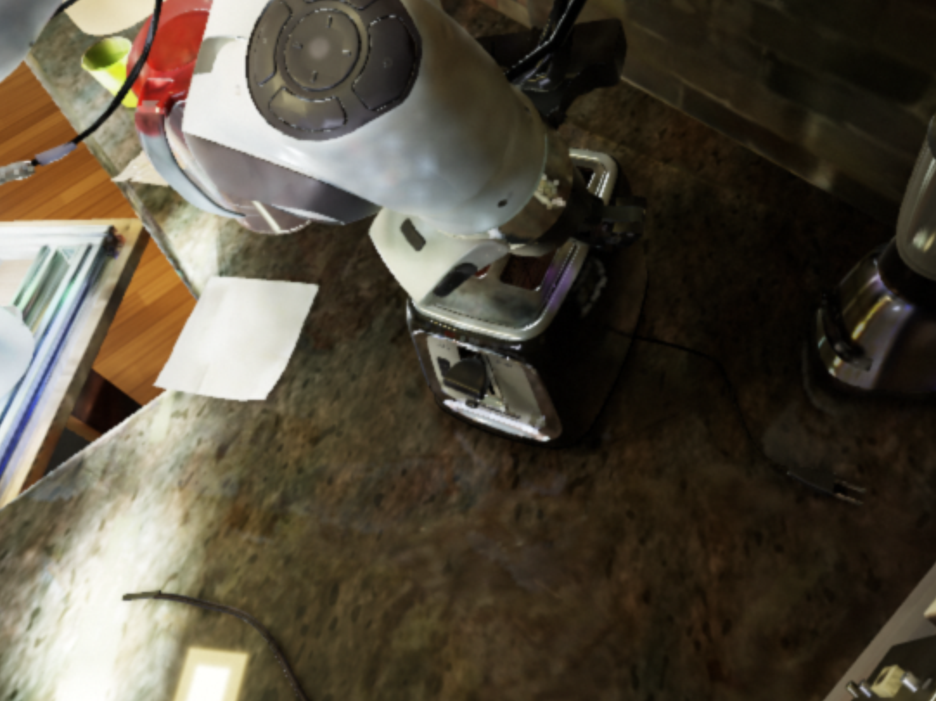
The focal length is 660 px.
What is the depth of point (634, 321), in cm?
66.1
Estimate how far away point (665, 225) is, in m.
0.779
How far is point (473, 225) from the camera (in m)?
0.346
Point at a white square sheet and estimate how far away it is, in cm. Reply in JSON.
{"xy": [234, 321], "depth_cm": 80.0}
